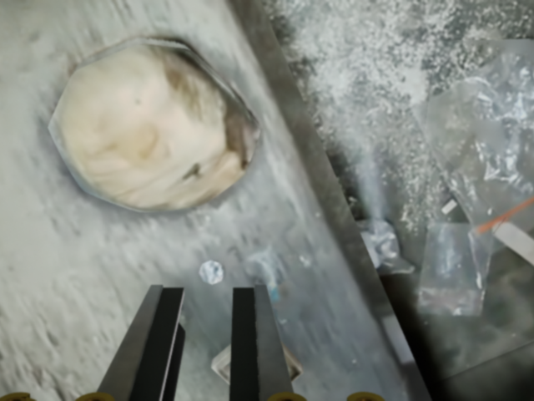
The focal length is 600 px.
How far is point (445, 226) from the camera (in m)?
0.344
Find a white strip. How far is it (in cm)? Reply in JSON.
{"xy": [522, 239], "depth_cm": 34.3}
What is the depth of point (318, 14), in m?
0.311
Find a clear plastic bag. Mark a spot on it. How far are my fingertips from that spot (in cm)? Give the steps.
Where the fingertips would meet: pixel (208, 315), depth ≈ 21.3 cm
Clear plastic bag: pixel (495, 113), depth ≈ 32.2 cm
Forward = object depth − fingertip depth = 32.2 − 21.3 = 10.9 cm
Right of the fingertips ≈ 14.9 cm
Down from the fingertips ≈ -8.8 cm
Straight-line distance = √(forward² + right² + down²) = √(10.9² + 14.9² + (-8.8)²) = 20.5 cm
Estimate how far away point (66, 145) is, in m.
0.203
